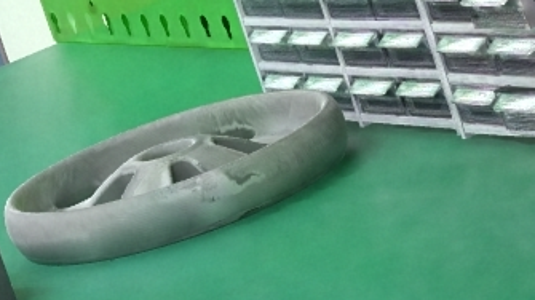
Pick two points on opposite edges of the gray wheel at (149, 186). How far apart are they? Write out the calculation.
Physical size ≈ 28.8 cm
Endpoints: (8, 234), (346, 121)
Size in pixels = sqrt((346 - 8)^2 + (234 - 121)^2) = 356 px
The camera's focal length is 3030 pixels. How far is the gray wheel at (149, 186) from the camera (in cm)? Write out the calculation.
Depth = focal length * physical size / size in pixels = 3030 * 28.8 / 356 = 245.1 cm
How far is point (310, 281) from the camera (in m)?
2.13
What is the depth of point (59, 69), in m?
3.34
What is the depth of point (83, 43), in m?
3.45
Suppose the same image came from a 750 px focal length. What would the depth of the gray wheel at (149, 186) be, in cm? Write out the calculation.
Depth = focal length * physical size / size in pixels = 750 * 28.8 / 356 = 60.7 cm
